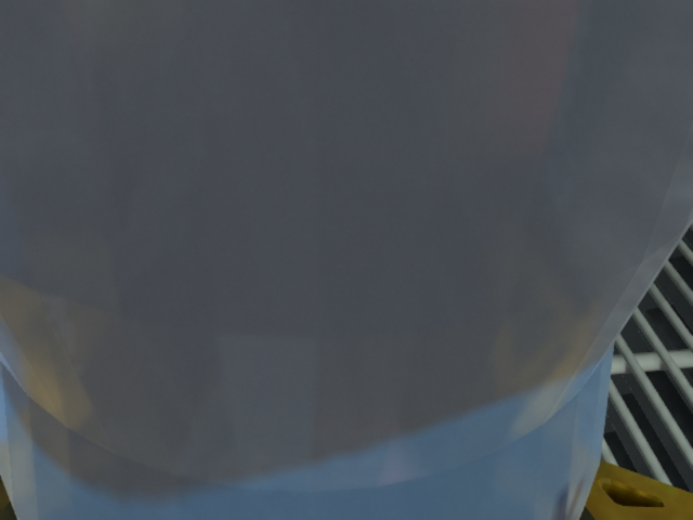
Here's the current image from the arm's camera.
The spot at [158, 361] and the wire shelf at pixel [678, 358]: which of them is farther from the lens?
The wire shelf at pixel [678, 358].
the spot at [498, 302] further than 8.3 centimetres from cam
Nope.
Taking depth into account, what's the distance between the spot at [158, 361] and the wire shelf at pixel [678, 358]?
About 20.3 centimetres.
